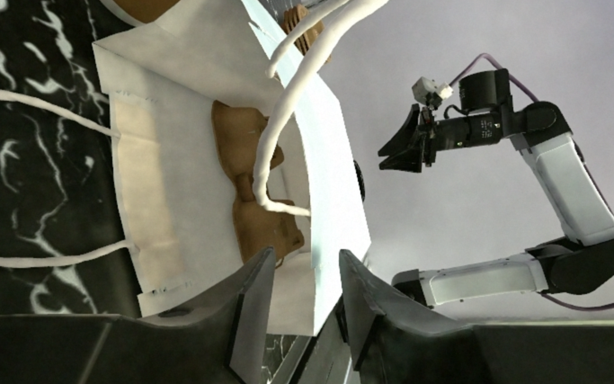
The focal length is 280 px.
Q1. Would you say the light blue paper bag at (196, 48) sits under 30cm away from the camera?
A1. Yes.

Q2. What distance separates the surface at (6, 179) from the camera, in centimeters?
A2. About 14.2cm.

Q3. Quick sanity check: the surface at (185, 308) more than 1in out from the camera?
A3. Yes.

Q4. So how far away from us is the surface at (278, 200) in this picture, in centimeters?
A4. About 34.6cm.

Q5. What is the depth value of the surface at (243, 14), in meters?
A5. About 0.189m.

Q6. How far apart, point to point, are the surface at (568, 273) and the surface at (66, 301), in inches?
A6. About 24.5in.

